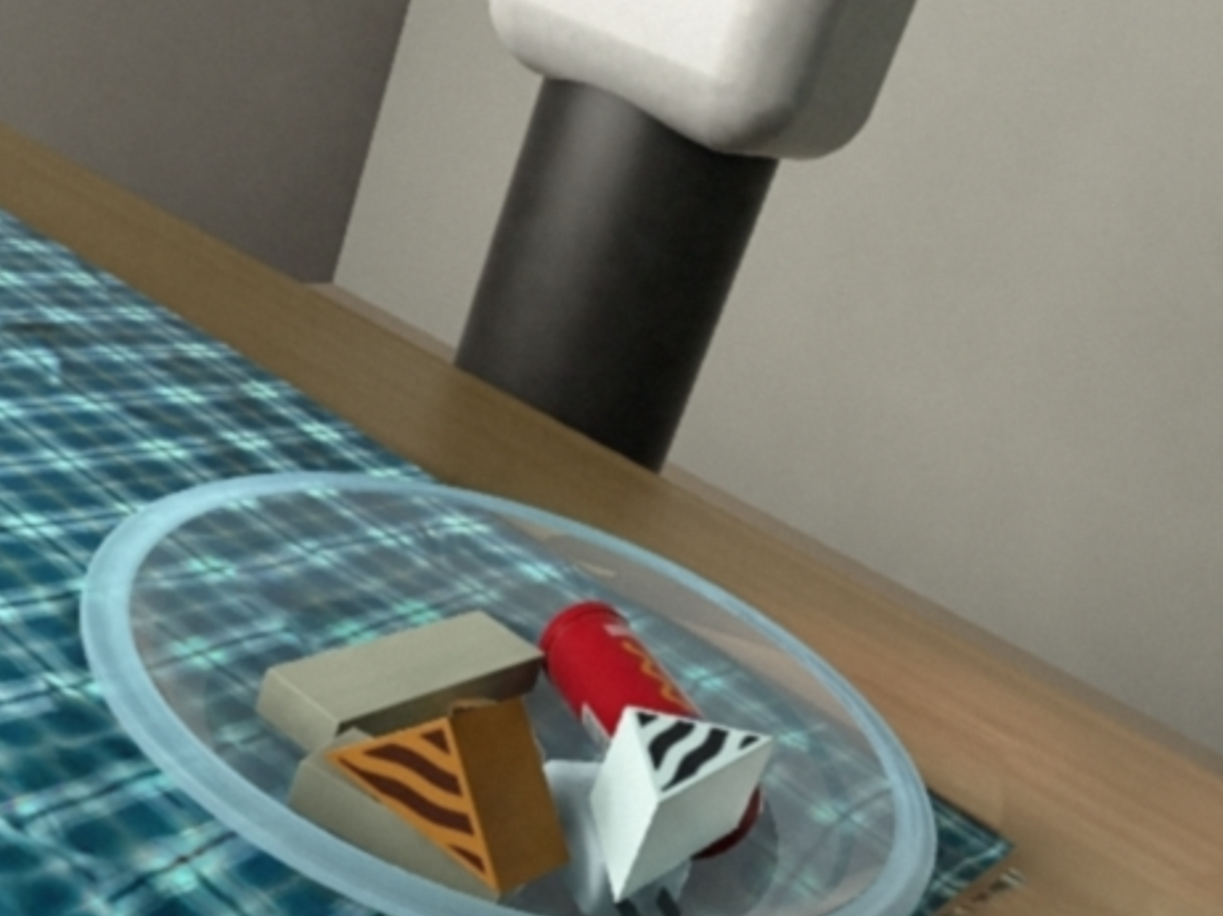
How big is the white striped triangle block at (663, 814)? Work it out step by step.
Real span ~ 4.6 cm
Endpoints: (632, 894), (700, 723)
Span in pixels = sqrt((700 - 632)**2 + (894 - 723)**2) = 184 px
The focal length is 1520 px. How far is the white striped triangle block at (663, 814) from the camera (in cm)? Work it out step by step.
Depth = focal length * real span / span in pixels = 1520 * 4.6 / 184 = 38.0 cm
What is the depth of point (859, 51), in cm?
72.4
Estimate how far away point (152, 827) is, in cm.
34.6
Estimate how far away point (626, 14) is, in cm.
70.1
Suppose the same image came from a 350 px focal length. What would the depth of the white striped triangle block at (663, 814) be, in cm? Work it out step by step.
Depth = focal length * real span / span in pixels = 350 * 4.6 / 184 = 8.7 cm
